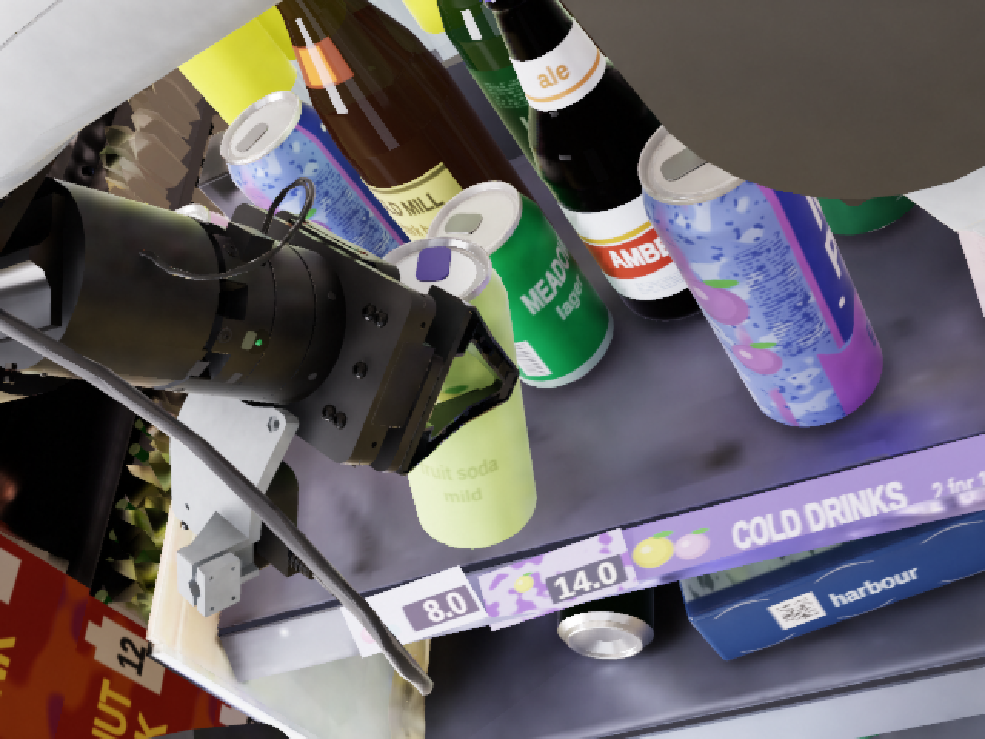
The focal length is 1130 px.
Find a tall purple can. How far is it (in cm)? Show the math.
Position in the image: (828, 347)
Edges: (698, 303), (829, 226)
Span in pixels = sqrt((829 - 698)^2 + (303 - 226)^2) = 152 px
Real span: about 6.4 cm
Depth = focal length * real span / span in pixels = 1130 * 6.4 / 152 = 47.6 cm
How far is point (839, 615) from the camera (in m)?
0.726
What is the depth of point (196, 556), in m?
0.399
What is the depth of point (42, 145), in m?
0.254
